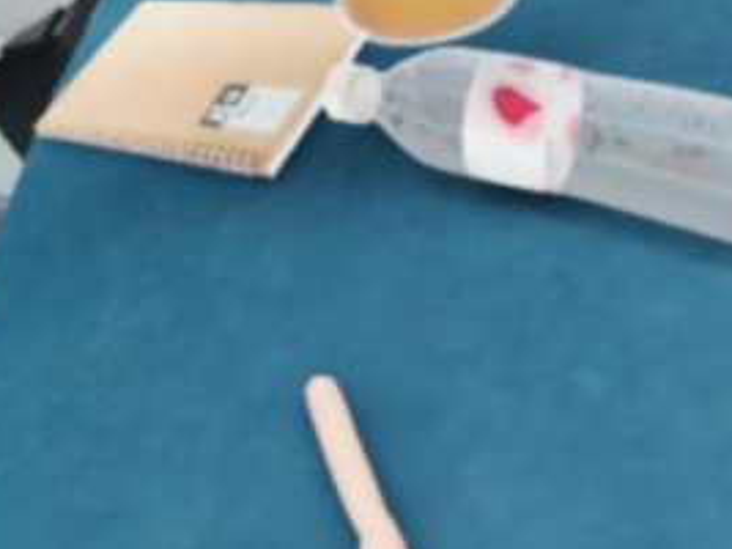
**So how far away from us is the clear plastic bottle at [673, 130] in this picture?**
11.9 inches

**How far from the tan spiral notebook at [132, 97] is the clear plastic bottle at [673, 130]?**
13.7 inches

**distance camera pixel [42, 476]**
13.4 inches

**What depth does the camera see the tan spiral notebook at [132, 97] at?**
19.6 inches

